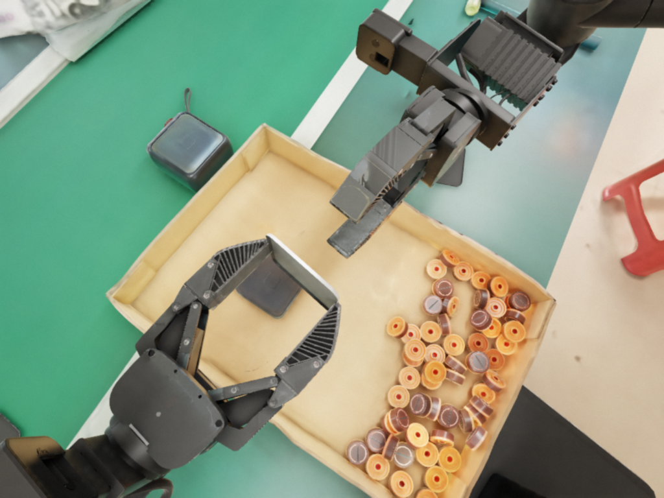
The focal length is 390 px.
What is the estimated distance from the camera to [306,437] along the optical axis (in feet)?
1.506

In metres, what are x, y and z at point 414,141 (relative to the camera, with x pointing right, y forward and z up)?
(0.059, 0.283, 0.077)

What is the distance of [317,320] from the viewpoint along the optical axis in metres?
0.516

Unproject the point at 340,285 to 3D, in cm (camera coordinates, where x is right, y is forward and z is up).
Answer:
(1.1, 53.3, -4.9)

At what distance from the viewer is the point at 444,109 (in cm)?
30.7

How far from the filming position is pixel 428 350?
19.76 inches

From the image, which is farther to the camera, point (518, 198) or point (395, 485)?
point (518, 198)

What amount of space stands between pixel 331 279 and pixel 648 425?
1.247 meters

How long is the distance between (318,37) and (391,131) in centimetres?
49.7

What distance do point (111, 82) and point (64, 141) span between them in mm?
124

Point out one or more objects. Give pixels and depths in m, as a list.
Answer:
- dark grey speaker [179,148]: 0.545 m
- rounded square panel [324,297]: 0.333 m
- knob [418,438]: 0.455 m
- red stool [628,188]: 1.320 m

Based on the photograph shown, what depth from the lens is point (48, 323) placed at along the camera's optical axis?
0.515 m

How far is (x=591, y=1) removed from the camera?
324 mm

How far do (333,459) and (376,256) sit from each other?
0.256 m

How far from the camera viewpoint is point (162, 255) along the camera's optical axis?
51.4 centimetres

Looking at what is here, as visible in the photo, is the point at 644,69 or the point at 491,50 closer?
the point at 491,50

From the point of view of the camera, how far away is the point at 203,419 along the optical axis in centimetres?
26.1

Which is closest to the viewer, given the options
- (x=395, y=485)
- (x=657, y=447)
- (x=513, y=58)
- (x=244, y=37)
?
(x=513, y=58)
